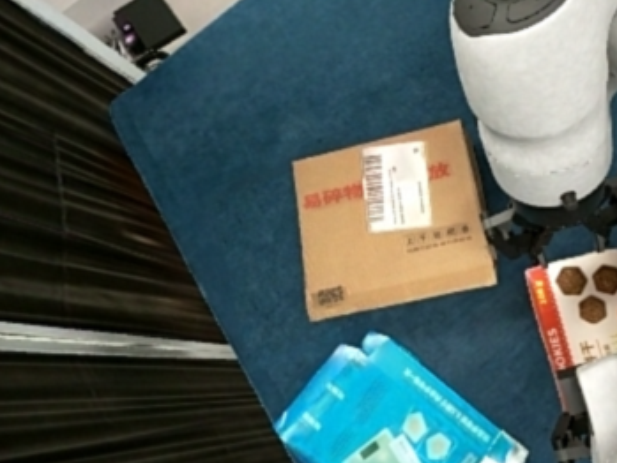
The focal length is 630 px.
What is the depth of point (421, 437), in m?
0.675
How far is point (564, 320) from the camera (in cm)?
63.3
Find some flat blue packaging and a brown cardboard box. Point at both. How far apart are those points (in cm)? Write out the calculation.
Flat blue packaging: at (402, 425), depth ≈ 68.4 cm
Brown cardboard box: at (368, 220), depth ≈ 68.9 cm
Offset in the image plane ≈ 22.4 cm
Depth offset = 68.9 − 68.4 = 0.5 cm
Distance = √(offset in the image plane² + depth offset²) = √(22.4² + 0.5²) = 22.4 cm
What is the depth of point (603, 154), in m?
0.423
